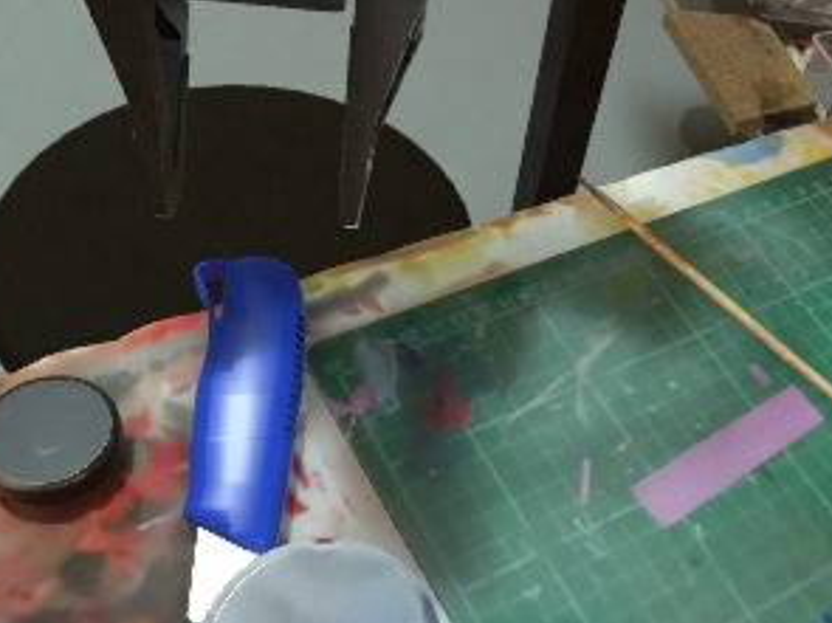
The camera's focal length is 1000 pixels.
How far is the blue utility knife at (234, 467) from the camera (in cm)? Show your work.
True size ≈ 3.1 cm
Edge pixels: (188, 466), (290, 470)
Size in pixels = √((290 − 188)² + (470 − 466)²) = 102 px
Depth = focal length × true size ÷ size in pixels = 1000 × 3.1 ÷ 102 = 30.4 cm
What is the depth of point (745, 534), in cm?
34.2
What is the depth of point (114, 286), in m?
0.723
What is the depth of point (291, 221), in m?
0.782
